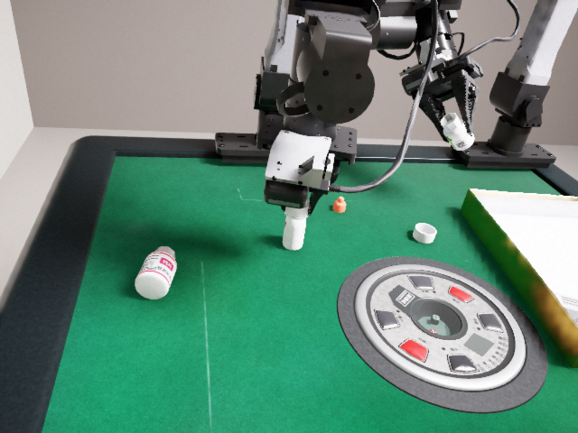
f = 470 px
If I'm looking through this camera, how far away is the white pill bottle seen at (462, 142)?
27.1 inches

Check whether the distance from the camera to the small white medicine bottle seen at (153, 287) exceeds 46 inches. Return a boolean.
False

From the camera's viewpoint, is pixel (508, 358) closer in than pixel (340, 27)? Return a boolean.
False

